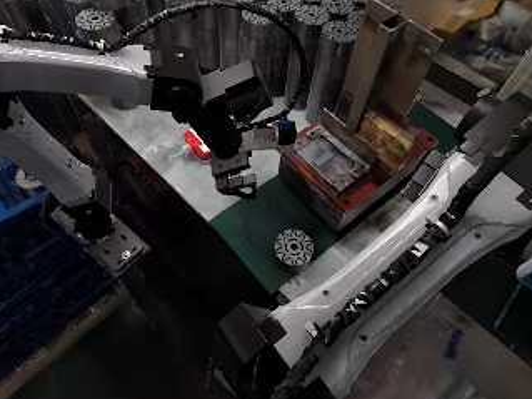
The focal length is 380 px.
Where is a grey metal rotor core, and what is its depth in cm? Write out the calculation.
Pixel: (301, 249)
Edges: (293, 230), (293, 273)
Span in pixels = 273 - 230 = 43 px
Real span ≈ 8.2 cm
Distance = focal length · real span / span in pixels = 380 · 8.2 / 43 = 72.5 cm
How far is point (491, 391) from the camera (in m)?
0.831
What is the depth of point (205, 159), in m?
0.869
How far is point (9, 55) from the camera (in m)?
0.405
